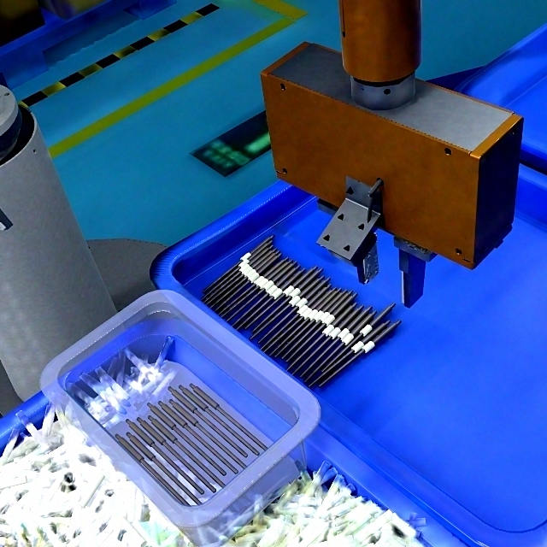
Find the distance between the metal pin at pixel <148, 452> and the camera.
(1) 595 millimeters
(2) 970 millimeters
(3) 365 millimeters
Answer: 1
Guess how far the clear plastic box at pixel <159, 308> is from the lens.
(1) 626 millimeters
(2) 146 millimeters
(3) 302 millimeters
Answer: 1
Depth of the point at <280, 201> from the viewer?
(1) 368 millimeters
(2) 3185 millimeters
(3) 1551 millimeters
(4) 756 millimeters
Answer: 4
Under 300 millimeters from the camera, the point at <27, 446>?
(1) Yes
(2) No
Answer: 2
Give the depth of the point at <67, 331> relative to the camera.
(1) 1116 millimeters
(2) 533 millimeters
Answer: 1
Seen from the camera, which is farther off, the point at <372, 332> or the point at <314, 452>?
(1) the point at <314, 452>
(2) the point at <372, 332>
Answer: 2
